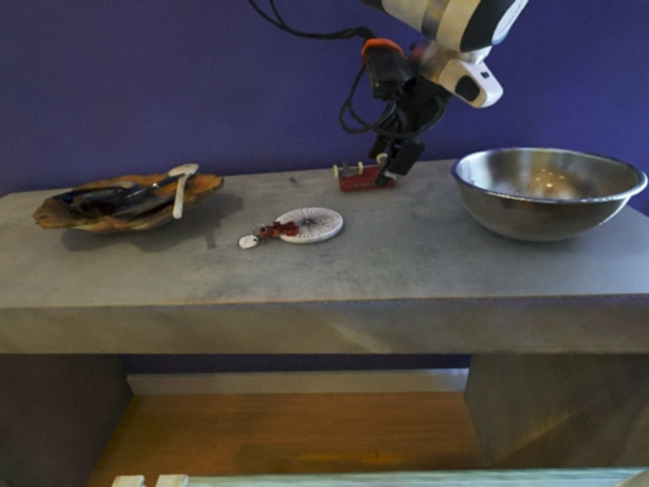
the red trinket near (242, 243) to the steel mixing bowl near (509, 181) straight line: 15.9 inches
distance the point at (380, 154) to the white coaster near (328, 223): 7.9 inches
the white coaster near (328, 223) observed depth: 20.6 inches
the red trinket near (242, 243) depth (from camera): 19.6 inches
3D dist the point at (277, 228) to the point at (275, 177): 10.7 inches
the point at (90, 131) z distance from camera: 28.8 inches
spatial distance the point at (90, 131) to the point at (463, 36): 29.5 inches
relative depth the point at (275, 177) wrt the steel mixing bowl near (509, 181): 7.7 inches
